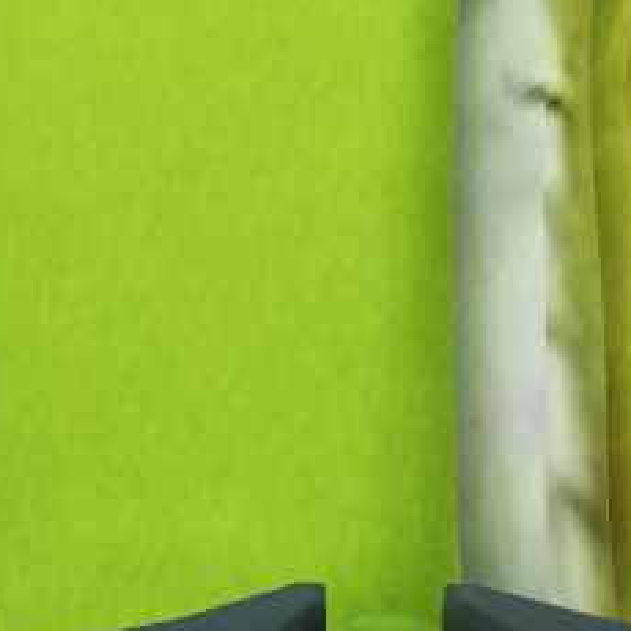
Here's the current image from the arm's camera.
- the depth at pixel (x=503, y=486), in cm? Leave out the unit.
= 12.9
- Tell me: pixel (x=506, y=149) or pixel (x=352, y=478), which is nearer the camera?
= pixel (x=352, y=478)
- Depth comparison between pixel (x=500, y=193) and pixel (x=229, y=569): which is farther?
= pixel (x=500, y=193)
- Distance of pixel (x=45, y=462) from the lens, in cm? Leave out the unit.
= 13.4
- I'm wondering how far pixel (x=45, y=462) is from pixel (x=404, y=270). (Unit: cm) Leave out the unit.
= 4.1
